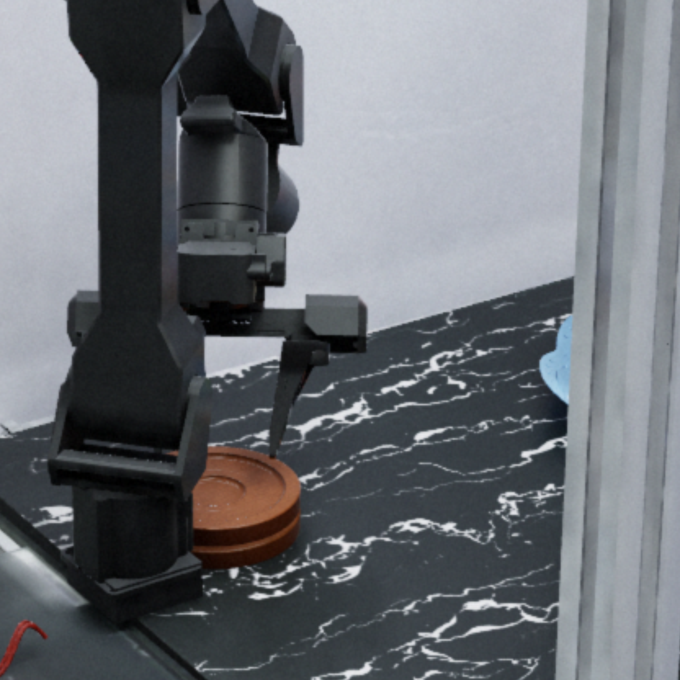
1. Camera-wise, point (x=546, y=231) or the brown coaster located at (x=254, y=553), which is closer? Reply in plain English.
When point (x=546, y=231) and the brown coaster located at (x=254, y=553) are compared by distance to the camera, the closer is the brown coaster located at (x=254, y=553).
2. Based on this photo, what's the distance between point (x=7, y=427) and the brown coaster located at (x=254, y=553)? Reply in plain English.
Measured in 3D, the distance from point (x=7, y=427) to the brown coaster located at (x=254, y=553) is 0.27m.
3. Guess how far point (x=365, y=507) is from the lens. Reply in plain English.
In this image, the depth of point (x=365, y=507) is roughly 2.38m.
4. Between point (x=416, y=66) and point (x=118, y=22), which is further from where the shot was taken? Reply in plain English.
Comparing point (x=118, y=22) with point (x=416, y=66), the object at greater depth is point (x=416, y=66).
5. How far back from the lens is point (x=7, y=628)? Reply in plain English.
The photo places point (x=7, y=628) at a depth of 2.25m.
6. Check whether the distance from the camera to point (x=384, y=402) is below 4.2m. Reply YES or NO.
YES.
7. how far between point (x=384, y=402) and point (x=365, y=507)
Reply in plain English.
The direct distance between point (x=384, y=402) and point (x=365, y=507) works out to 0.15m.
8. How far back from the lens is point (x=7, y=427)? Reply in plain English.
From the lens, point (x=7, y=427) is about 2.50m away.
